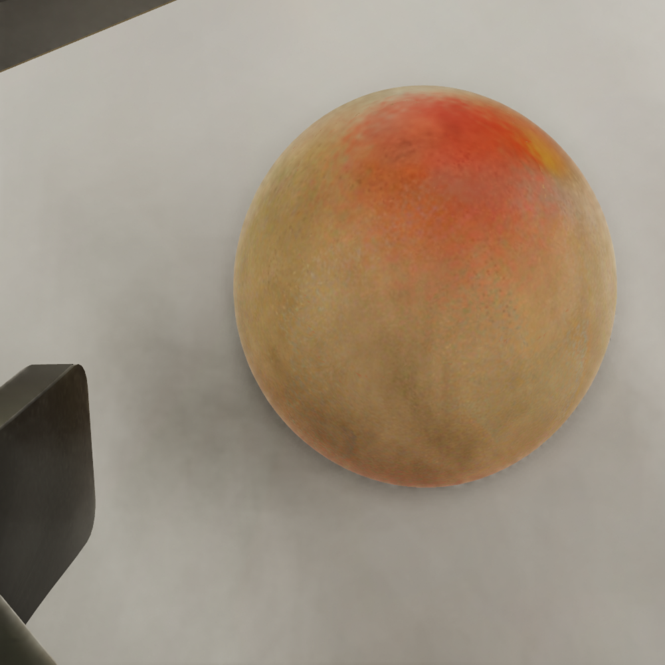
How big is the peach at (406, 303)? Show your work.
Actual size ≈ 7.0 cm
Opposite edges: (286, 424), (562, 148)
Size in the image = √((562 - 286)² + (424 - 148)²) = 390 px
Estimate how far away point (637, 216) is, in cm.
24.1
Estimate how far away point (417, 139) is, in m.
0.161
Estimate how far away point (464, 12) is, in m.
0.260
